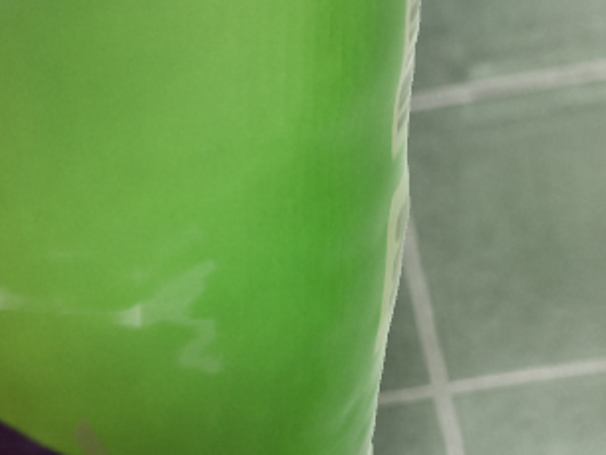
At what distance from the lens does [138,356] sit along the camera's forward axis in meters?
0.118

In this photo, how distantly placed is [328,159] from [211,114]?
1.5 centimetres

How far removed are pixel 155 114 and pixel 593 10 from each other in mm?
78

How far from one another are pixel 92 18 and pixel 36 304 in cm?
2.8

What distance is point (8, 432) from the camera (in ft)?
0.400

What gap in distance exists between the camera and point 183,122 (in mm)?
106

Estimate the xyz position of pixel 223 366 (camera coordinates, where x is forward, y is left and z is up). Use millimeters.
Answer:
(122, 7, -13)

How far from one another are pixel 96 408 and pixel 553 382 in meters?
0.090

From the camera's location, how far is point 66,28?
0.100 meters

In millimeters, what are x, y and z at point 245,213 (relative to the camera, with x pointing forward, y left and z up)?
(113, 5, 1)

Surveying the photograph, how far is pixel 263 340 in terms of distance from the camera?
0.402 ft

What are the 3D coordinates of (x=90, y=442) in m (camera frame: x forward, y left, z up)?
(0.122, 0.020, -0.020)

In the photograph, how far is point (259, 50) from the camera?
0.348 feet

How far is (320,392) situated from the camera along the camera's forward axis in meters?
0.132

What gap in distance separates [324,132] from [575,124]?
0.216ft

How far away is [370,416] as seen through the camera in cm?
14.7

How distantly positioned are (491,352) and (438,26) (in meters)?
0.050

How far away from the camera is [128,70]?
0.102 meters
